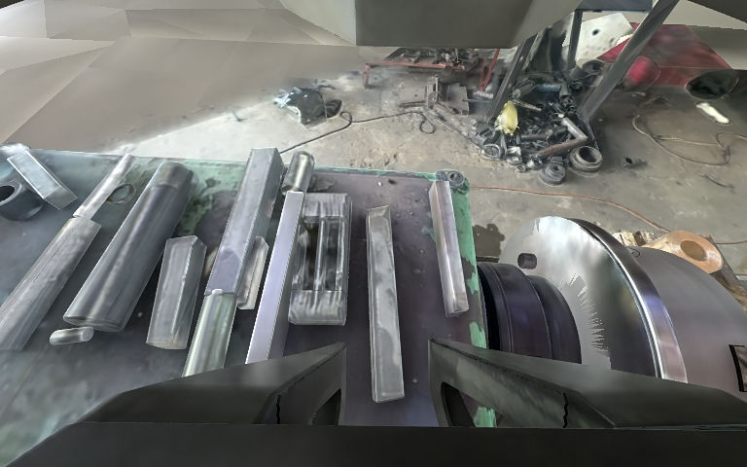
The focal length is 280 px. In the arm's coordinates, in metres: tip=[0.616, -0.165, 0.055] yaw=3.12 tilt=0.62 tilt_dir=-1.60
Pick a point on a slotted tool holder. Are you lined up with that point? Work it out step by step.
Slotted tool holder: pixel (325, 298)
Where the gripper would land, going straight down: (385, 360)
Error right in the picture ≈ -0.026 m
Error up in the picture ≈ 0.025 m
Picture right, in the arm's axes = (cos(yaw), sin(yaw)) = (cos(3.12), sin(3.12)) = (-1.000, 0.022)
Picture up, in the arm's axes = (-sin(yaw), cos(yaw)) = (-0.022, -1.000)
Move = error right * picture right + error up * picture up = -0.026 * (-1.000, 0.022) + 0.025 * (-0.022, -1.000) = (0.025, -0.026) m
New position = tip + move = (0.616, -0.165) + (0.025, -0.026) = (0.641, -0.191) m
Distance to move = sqrt(0.025^2 + (-0.026)^2) = 0.036 m
Lined up (within 0.02 m)? 0.036 >= 0.02, so no
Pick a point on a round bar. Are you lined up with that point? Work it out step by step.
Round bar: pixel (97, 308)
Where the gripper would land, going straight down: (385, 360)
Error right in the picture ≈ -0.119 m
Error up in the picture ≈ 0.019 m
Picture right, in the arm's axes = (cos(yaw), sin(yaw)) = (cos(3.12), sin(3.12)) = (-1.000, 0.022)
Picture up, in the arm's axes = (-sin(yaw), cos(yaw)) = (-0.022, -1.000)
Move = error right * picture right + error up * picture up = -0.119 * (-1.000, 0.022) + 0.019 * (-0.022, -1.000) = (0.119, -0.022) m
New position = tip + move = (0.616, -0.165) + (0.119, -0.022) = (0.735, -0.187) m
Distance to move = sqrt(0.119^2 + (-0.022)^2) = 0.121 m
Lined up (within 0.02 m)? 0.121 >= 0.02, so no
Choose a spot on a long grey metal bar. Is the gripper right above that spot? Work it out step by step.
Long grey metal bar: pixel (222, 276)
Where the gripper would land, going straight down: (385, 360)
Error right in the picture ≈ -0.074 m
Error up in the picture ≈ 0.035 m
Picture right, in the arm's axes = (cos(yaw), sin(yaw)) = (cos(3.12), sin(3.12)) = (-1.000, 0.022)
Picture up, in the arm's axes = (-sin(yaw), cos(yaw)) = (-0.022, -1.000)
Move = error right * picture right + error up * picture up = -0.074 * (-1.000, 0.022) + 0.035 * (-0.022, -1.000) = (0.073, -0.037) m
New position = tip + move = (0.616, -0.165) + (0.073, -0.037) = (0.689, -0.202) m
Distance to move = sqrt(0.073^2 + (-0.037)^2) = 0.082 m
Lined up (within 0.02 m)? 0.082 >= 0.02, so no
